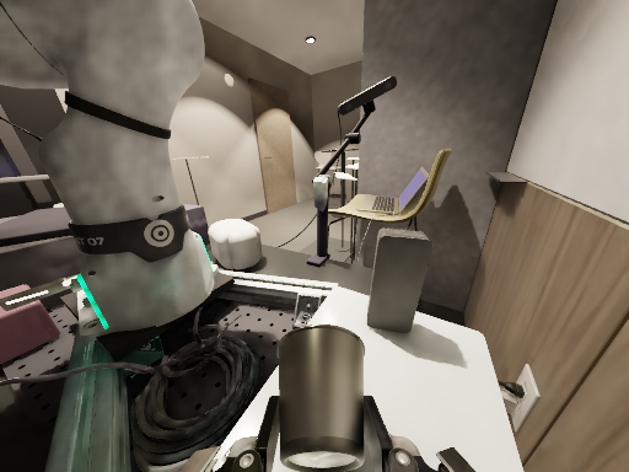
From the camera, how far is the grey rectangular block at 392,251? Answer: ~21.1 centimeters.
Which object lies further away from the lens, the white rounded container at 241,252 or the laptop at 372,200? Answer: The laptop.
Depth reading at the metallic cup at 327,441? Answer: ~10.1 centimeters.
